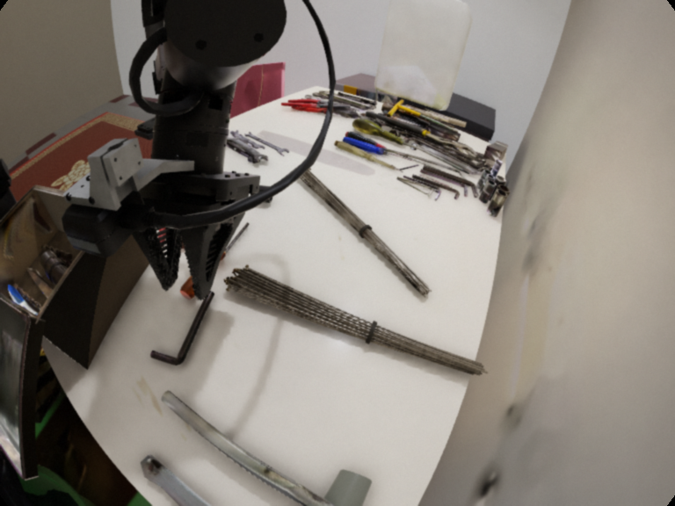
> Would you say the hex key seen at [190, 340] or the white canister seen at [418, 71] is farther from the camera?
A: the hex key
B: the white canister
B
> Is pixel [177, 46] nearer the camera than pixel [161, 69], or is it the reverse?
A: pixel [161, 69]
B: pixel [177, 46]
B
> What's the range from the camera to pixel [161, 18]?
A: 40.4 centimeters
B: 17.8 centimeters
C: 26.8 centimeters
D: 11.8 centimeters
D
> From the camera, how far is pixel [181, 225]?
A: 8.0 centimeters
B: 11.8 centimeters
C: 5.4 centimeters
D: 3.6 centimeters
B
> Can you tell if pixel [199, 105] is more than 9 centimeters away from the camera?
A: No
B: Yes
B
